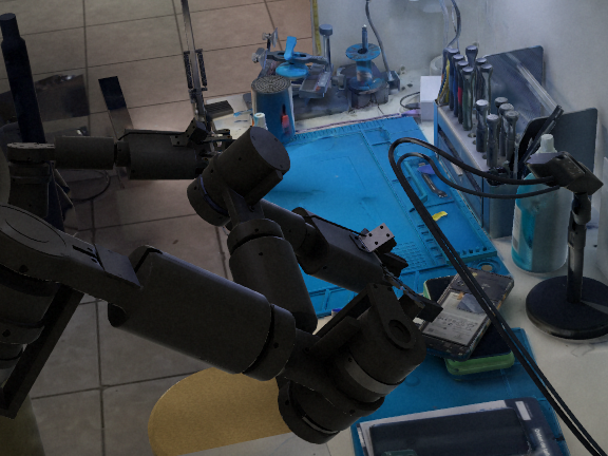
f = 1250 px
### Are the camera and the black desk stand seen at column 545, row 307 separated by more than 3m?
No.

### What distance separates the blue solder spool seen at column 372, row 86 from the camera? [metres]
2.0m.

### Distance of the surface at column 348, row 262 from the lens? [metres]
1.4m.

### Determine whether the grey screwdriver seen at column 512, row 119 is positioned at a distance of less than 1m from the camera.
No.

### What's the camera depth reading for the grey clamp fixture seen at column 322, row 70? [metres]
2.0m.

